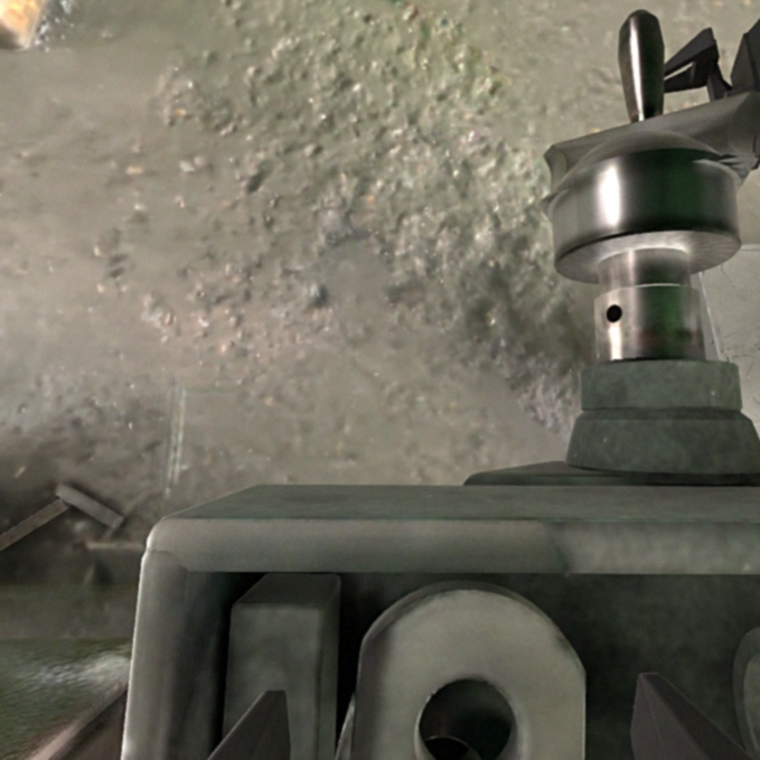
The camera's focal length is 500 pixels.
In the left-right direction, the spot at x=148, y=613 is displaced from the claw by 5.1 cm to the left.
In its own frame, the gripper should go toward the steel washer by 0.4 cm to the left and 0.0 cm up.
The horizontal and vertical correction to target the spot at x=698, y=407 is 7.1 cm to the right and 2.2 cm up.
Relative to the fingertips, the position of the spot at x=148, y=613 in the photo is higher.
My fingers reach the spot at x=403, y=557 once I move 0.9 cm to the left, 2.0 cm up and 1.1 cm forward.
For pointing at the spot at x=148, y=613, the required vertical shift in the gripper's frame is up.
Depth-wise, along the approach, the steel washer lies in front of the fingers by 0.9 cm.
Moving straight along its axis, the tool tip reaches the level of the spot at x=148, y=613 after 0.7 cm.
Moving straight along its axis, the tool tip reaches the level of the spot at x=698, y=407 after 6.9 cm.
